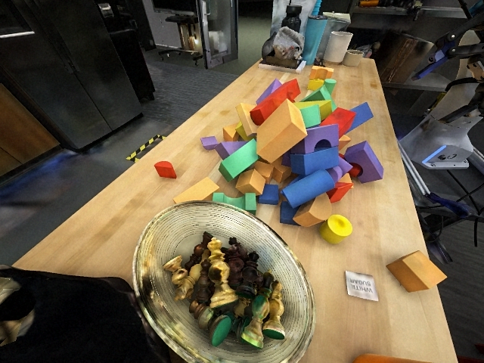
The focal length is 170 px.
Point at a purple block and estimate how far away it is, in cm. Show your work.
Pixel: (360, 150)
Edge pixels: (353, 145), (374, 180)
Size in pixels = sqrt((374 - 353)^2 + (180 - 145)^2) = 41 px
Real size: about 8.4 cm
Depth = focal length * real size / size in pixels = 170 * 8.4 / 41 = 34.8 cm
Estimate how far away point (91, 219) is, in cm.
30.2
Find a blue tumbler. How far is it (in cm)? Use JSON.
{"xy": [309, 47], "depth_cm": 81.8}
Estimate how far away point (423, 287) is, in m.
0.22
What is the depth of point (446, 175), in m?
0.58
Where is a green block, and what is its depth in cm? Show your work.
Pixel: (226, 168)
Edge pixels: (234, 152), (246, 168)
Size in pixels = sqrt((246 - 234)^2 + (168 - 152)^2) = 20 px
Real size: about 3.5 cm
Depth = focal length * real size / size in pixels = 170 * 3.5 / 20 = 29.8 cm
